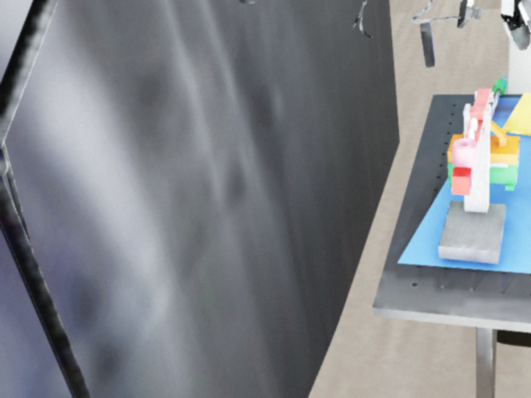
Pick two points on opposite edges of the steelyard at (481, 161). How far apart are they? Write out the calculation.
True span: about 19.6 cm
Edge pixels: (467, 261), (492, 91)
Span in pixels = sqrt((492 - 467)^2 + (261 - 91)^2) = 172 px
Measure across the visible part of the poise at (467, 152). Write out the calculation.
True span: about 2.3 cm
Edge pixels: (452, 152), (477, 152)
Span in pixels = 477 - 452 = 25 px
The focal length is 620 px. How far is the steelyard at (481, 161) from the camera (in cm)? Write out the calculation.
Depth = focal length * true span / span in pixels = 620 * 19.6 / 172 = 70.7 cm
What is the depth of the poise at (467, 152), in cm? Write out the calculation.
Depth = focal length * true span / span in pixels = 620 * 2.3 / 25 = 57.0 cm
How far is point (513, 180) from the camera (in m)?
0.730
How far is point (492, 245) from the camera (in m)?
0.662
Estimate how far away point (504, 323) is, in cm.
60.4
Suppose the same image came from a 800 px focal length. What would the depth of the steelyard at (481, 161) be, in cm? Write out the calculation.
Depth = focal length * true span / span in pixels = 800 * 19.6 / 172 = 91.2 cm
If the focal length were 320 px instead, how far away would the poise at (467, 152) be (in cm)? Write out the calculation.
Depth = focal length * true span / span in pixels = 320 * 2.3 / 25 = 29.4 cm
